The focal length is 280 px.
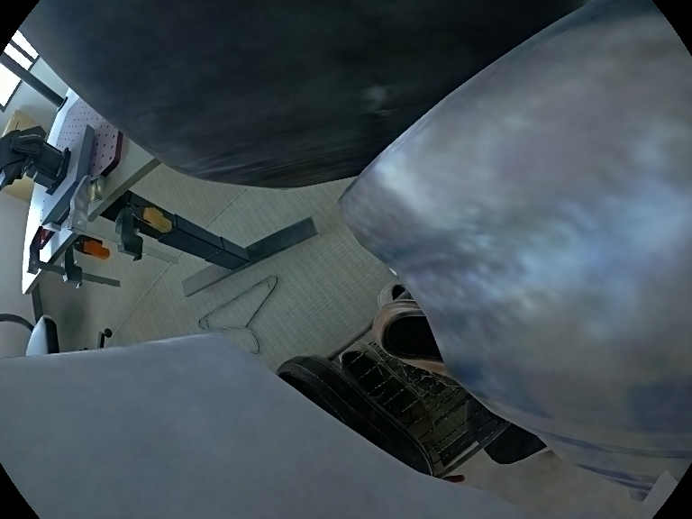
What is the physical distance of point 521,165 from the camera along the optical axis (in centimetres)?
7.8

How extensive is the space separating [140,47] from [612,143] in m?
0.17

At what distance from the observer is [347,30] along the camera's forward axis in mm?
86

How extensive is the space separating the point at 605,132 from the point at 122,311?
1.65m

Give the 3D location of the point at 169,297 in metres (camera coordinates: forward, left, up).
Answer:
(1.071, 0.799, -0.174)

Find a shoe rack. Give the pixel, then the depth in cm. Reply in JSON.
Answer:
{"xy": [443, 475], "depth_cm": 33.2}

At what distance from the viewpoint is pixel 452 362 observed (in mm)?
172

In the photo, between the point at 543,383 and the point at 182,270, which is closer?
the point at 543,383

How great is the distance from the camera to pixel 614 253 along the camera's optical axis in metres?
0.07

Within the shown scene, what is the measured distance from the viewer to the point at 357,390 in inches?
14.39

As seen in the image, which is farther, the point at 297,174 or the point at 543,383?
the point at 297,174

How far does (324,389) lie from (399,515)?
0.28m

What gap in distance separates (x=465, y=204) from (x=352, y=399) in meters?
0.32

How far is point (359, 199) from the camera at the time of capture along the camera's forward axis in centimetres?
17.3

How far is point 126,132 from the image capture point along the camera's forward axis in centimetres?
11.1

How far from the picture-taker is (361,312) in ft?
3.10

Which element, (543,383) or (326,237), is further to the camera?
(326,237)

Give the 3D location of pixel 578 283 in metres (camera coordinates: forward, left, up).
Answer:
(0.081, -0.091, -0.009)
